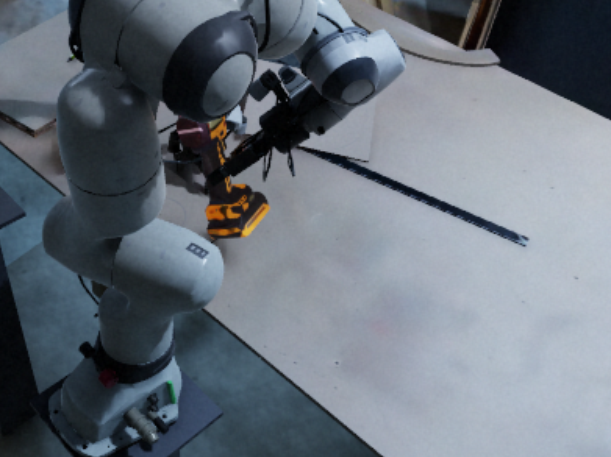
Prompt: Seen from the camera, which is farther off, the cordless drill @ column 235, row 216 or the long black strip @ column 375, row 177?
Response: The long black strip

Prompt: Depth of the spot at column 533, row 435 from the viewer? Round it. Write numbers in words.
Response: One hundred twenty-five centimetres

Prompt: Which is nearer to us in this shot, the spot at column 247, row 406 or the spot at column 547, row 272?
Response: The spot at column 547, row 272

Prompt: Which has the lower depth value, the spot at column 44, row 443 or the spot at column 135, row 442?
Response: The spot at column 135, row 442

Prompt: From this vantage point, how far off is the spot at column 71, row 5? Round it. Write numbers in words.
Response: Seventy centimetres

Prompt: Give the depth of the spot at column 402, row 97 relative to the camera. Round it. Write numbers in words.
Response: One hundred ninety-one centimetres

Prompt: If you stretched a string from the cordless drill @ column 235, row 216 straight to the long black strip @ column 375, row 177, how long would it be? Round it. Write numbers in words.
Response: Fifty-six centimetres

